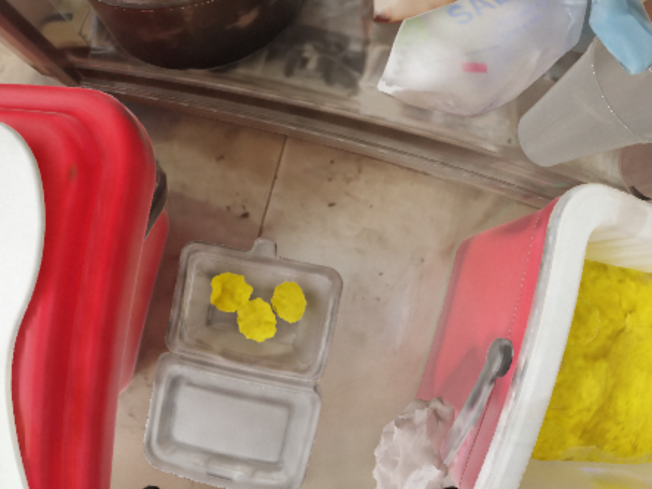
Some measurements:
Input: Tell me the distance from the camera to the point at (253, 315).
A) 0.43 metres B) 2.04 metres C) 4.42 metres D) 0.94 metres
Output: A) 0.43 metres
Input: Tell me the distance between the translucent plastic cup at pixel (552, 128) and the point at (253, 315).
A) 0.19 metres B) 0.33 metres C) 0.57 metres
Output: B) 0.33 metres
Input: What's the depth of the point at (90, 128) in this frame?
A) 0.08 metres B) 0.59 metres C) 0.16 metres D) 0.31 metres
Output: C) 0.16 metres
Input: Is the translucent plastic cup at pixel (552, 128) out past 0.57 metres from the camera?
A) Yes B) No
Output: B) No
